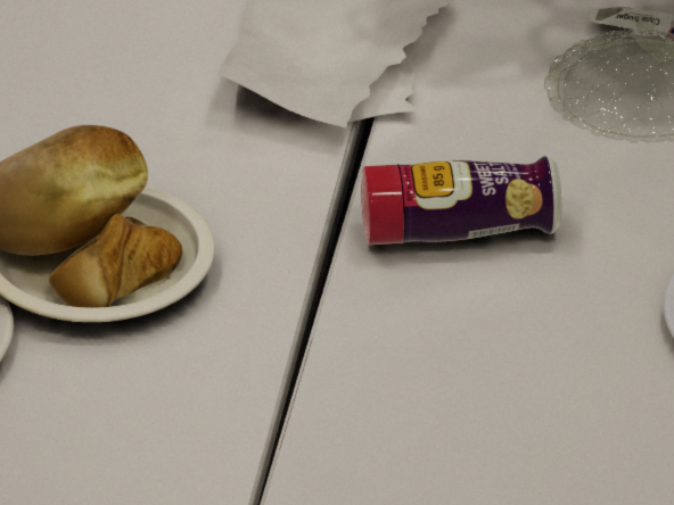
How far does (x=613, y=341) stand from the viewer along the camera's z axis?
6.793 feet

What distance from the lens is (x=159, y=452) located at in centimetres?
198.7

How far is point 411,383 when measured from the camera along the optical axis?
2.038m

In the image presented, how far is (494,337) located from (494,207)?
0.096m

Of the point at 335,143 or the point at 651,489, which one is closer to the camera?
the point at 651,489

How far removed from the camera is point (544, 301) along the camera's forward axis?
6.906 feet

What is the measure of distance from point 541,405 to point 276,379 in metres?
0.158

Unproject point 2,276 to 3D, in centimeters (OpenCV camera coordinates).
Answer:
(-20.2, 1.5, 209.6)

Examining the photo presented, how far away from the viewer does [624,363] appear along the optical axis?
2053 mm

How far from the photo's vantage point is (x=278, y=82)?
2.279 m

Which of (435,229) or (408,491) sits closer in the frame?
(408,491)

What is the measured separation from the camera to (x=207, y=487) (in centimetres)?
196.0

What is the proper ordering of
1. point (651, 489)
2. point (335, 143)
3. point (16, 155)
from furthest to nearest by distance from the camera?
point (335, 143)
point (16, 155)
point (651, 489)

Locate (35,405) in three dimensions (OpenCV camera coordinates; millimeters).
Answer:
(-176, 90, 2025)

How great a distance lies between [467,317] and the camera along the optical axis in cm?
209.2

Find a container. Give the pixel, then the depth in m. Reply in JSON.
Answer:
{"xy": [495, 188], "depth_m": 2.131}

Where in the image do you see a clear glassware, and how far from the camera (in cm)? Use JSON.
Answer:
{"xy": [629, 94], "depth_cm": 225.7}

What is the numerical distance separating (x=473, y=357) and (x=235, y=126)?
296mm

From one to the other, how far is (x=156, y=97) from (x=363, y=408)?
36.9 centimetres

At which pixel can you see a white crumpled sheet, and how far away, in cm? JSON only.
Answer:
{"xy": [317, 15], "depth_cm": 237.4}

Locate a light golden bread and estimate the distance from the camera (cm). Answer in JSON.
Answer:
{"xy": [112, 171], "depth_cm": 210.4}
